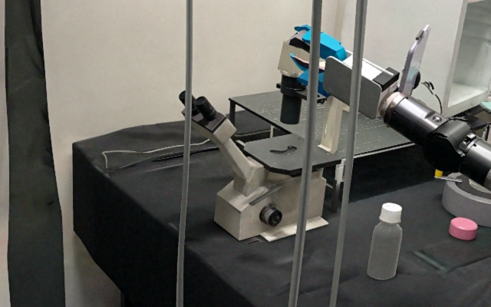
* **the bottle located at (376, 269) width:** 0.2 feet
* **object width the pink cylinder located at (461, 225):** 0.2 feet
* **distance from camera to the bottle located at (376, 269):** 4.5 feet
